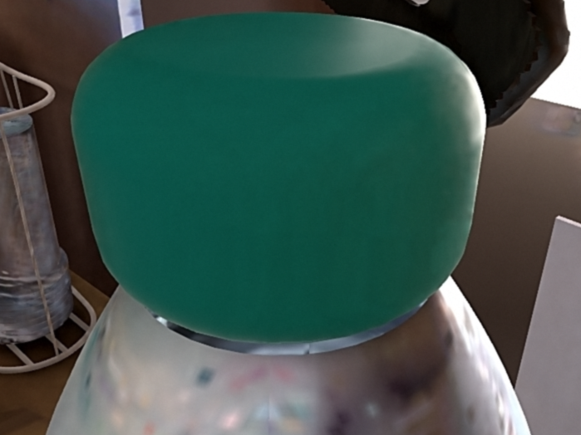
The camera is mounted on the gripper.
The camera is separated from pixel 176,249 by 3.4 cm.
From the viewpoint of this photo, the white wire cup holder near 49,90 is 38.3 cm away.
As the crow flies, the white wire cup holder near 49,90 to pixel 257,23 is 37.2 cm.
